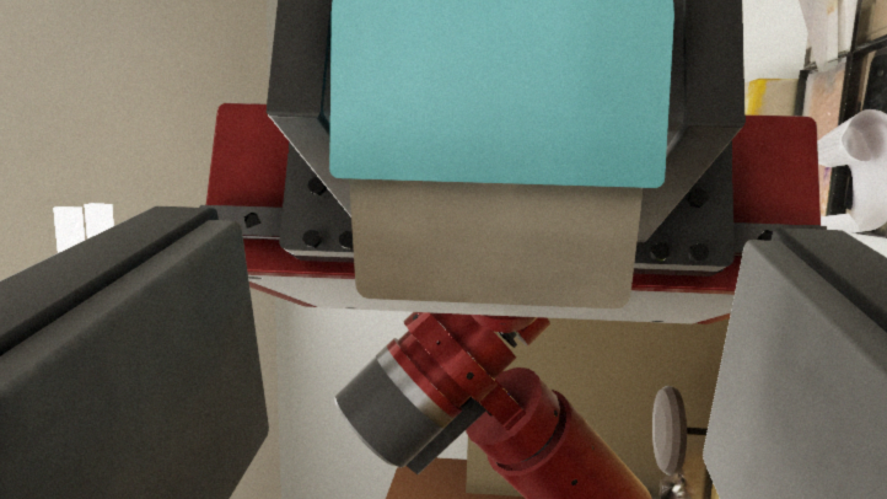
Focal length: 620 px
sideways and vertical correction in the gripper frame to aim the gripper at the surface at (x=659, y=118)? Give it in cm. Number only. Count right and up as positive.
[+1.9, +2.2]
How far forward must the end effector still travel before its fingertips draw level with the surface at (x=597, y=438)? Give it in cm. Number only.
27.2
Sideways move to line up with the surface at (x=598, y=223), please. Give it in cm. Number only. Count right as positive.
+1.3
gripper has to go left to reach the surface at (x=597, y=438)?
no
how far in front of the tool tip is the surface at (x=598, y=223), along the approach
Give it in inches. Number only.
0.6
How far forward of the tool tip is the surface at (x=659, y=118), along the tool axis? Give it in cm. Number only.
1.5
